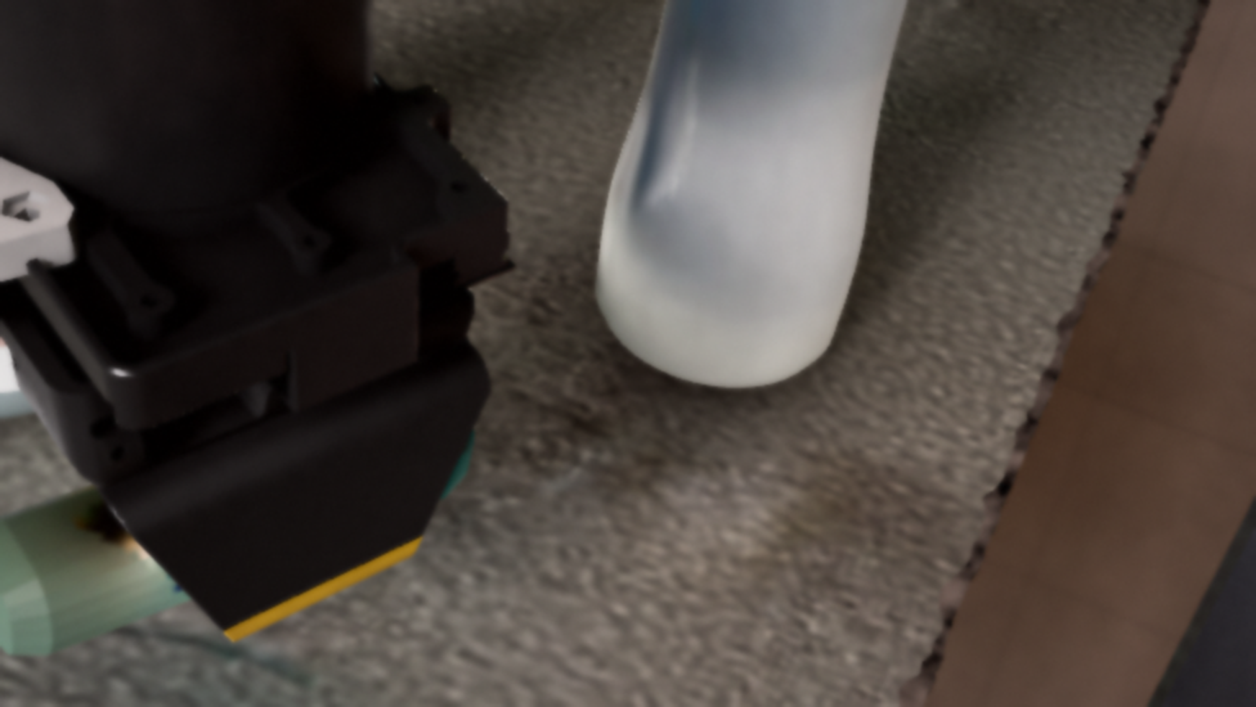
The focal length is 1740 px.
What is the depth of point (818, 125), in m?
0.402
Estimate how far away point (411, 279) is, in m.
0.225
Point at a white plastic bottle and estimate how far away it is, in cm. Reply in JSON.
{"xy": [772, 218], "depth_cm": 41.4}
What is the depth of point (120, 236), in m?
0.228
